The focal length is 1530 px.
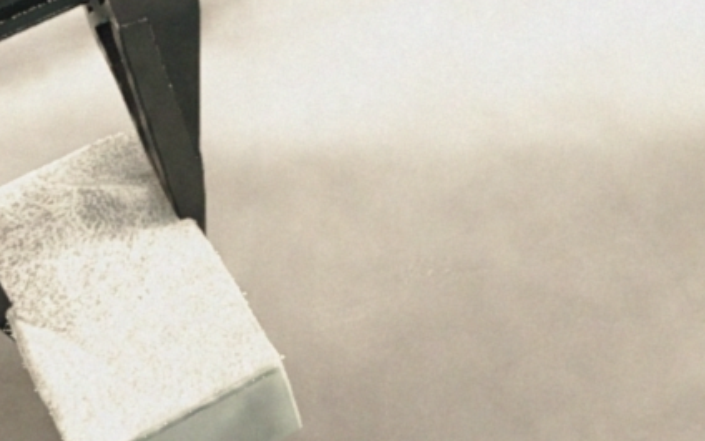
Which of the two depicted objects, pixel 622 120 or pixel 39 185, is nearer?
pixel 39 185

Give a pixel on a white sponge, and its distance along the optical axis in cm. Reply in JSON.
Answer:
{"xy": [168, 405], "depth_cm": 38.5}

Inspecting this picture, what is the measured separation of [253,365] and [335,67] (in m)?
0.185

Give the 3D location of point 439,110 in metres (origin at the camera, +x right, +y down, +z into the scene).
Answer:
(0.030, -0.038, 0.527)

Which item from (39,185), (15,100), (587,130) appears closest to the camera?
(39,185)

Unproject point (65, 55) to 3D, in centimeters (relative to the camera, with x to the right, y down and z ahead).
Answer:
(-10.9, -6.3, 57.7)

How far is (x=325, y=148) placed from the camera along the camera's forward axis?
522mm

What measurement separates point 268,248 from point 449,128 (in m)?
0.076

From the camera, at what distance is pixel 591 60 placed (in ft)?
1.741

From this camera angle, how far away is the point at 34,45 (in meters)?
0.582

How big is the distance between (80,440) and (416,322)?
0.415 feet

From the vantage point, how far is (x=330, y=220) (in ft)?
1.649

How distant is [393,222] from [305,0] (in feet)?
0.383

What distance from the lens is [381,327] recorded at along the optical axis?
0.472 metres

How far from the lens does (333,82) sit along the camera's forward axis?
1.785 feet

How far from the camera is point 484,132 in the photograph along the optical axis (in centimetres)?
51.6

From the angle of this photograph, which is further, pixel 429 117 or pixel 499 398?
pixel 429 117

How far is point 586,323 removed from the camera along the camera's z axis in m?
0.461
